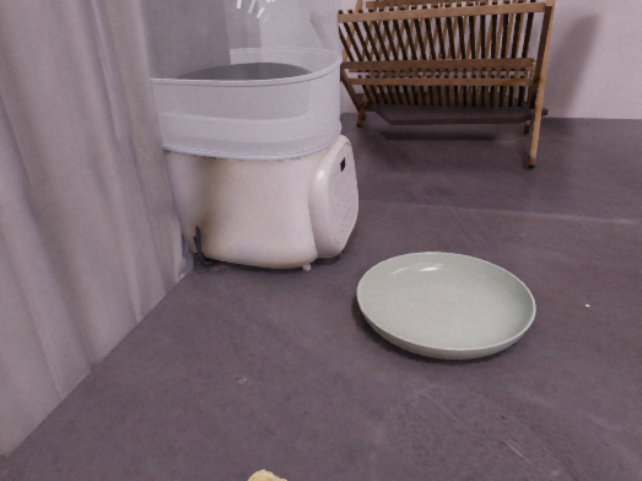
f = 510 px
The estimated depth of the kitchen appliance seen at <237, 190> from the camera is 63 centimeters.
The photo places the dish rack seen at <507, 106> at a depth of 121 centimeters.
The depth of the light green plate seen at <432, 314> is 61 centimeters.
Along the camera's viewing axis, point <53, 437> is 47 centimeters out.
